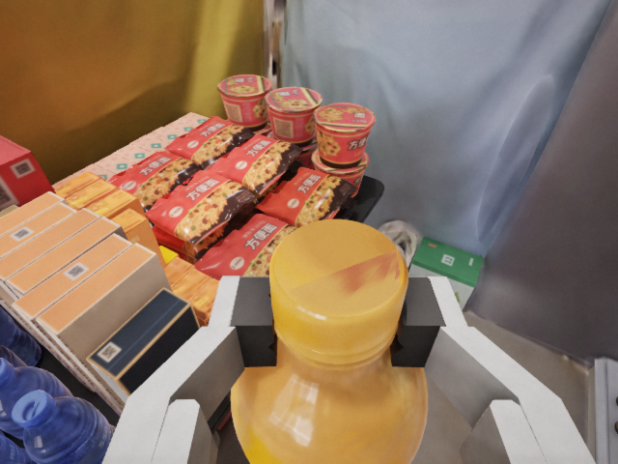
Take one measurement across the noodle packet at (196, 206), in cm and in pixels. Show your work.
Actual span ≈ 16.5 cm
Opposite edges: (166, 231), (231, 179)
Span in the image = √((231 − 166)² + (231 − 179)²) = 83 px
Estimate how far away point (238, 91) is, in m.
0.870
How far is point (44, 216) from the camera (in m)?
0.414
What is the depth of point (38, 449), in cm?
36.0
